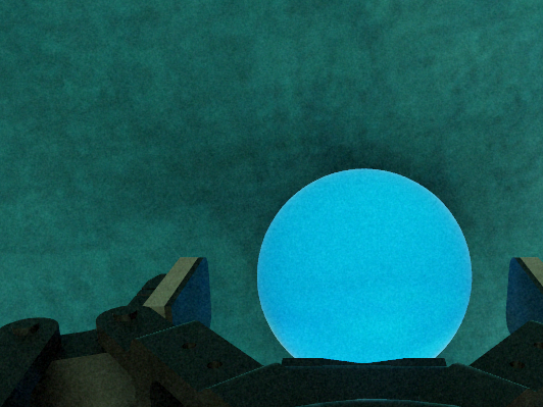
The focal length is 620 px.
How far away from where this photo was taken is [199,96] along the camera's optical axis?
0.20m

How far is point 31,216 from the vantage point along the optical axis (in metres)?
0.22

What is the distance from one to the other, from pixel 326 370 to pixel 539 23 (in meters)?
0.13

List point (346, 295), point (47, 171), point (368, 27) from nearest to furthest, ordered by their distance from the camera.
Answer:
1. point (346, 295)
2. point (368, 27)
3. point (47, 171)

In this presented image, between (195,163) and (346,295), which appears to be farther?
(195,163)

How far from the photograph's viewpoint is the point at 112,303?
8.95 inches

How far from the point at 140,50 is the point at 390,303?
0.371 feet

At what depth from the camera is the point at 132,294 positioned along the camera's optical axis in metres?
0.23

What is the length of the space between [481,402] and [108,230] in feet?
0.53

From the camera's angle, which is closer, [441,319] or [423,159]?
[441,319]

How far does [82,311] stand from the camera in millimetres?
230

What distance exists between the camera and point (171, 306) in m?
0.14

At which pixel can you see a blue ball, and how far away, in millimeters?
(357,271), 151 millimeters

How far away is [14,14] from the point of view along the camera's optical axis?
0.20 meters

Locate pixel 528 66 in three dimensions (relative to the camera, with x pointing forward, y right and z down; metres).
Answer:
(0.189, 0.080, -0.043)

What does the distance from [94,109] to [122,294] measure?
0.06 m

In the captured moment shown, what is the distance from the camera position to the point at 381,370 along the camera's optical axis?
0.362ft

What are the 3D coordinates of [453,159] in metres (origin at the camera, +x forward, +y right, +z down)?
(0.199, 0.059, -0.014)
